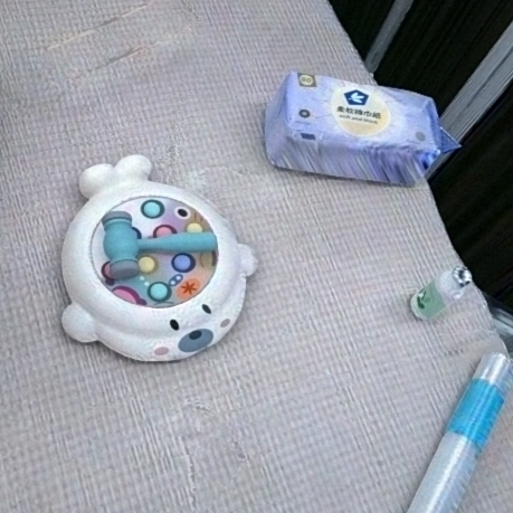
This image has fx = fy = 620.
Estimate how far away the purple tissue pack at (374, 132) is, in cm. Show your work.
Actual span ≈ 27.0 cm
Endpoints: (266, 116), (461, 146)
Span in the image = sqrt((461 - 266)^2 + (146 - 116)^2) = 197 px
Distance = focal length * actual span / span in the image = 620 * 27.0 / 197 = 85.0 cm
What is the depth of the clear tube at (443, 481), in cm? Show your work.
Actual span ≈ 4.5 cm
Endpoints: (425, 473), (463, 491)
Span in the image = sqrt((463 - 425)^2 + (491 - 473)^2) = 42 px
Distance = focal length * actual span / span in the image = 620 * 4.5 / 42 = 66.4 cm
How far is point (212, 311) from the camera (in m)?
0.696
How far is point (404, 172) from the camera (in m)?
0.858
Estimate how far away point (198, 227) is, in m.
0.713
